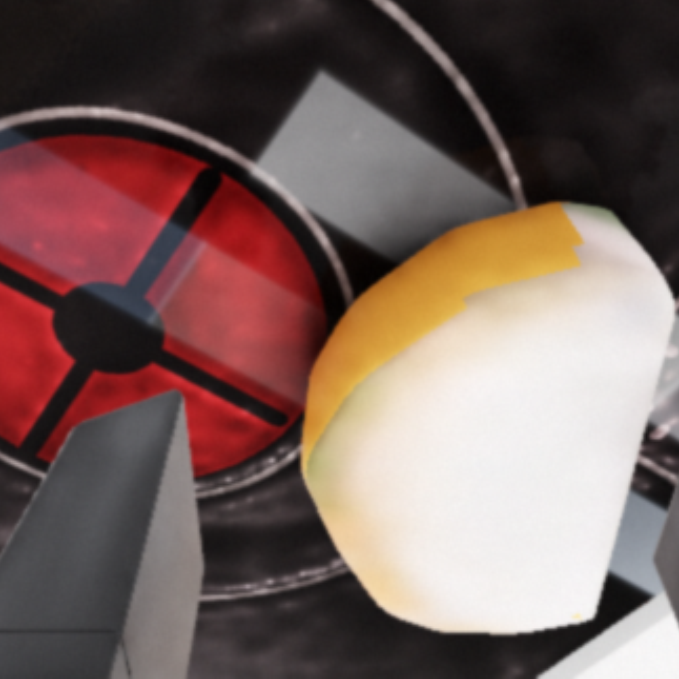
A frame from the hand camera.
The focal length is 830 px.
Prompt: How far laterally do the gripper fingers have to travel to be aligned with the food at [488, 463]? I need it in centimetres. Format: JSON Use signs: + is right.
Response: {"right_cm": 0.7}

Prompt: how far left-right is the surface at [362, 307] relative to the hand
I need it in centimetres. Format: JSON Use signs: + is right.
Response: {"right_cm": -0.7}

Prompt: quick check: the surface at [610, 488] left or right of the tool tip
Format: JSON
Response: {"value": "right"}

Prompt: remaining TCP advance to the food at [488, 463]? I need it in centimetres. Format: JSON
Response: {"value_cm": 0.7}

Prompt: The surface at [362, 307] is how far from the camera? I need it in centimetres. Format: JSON
Response: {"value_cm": 10.1}

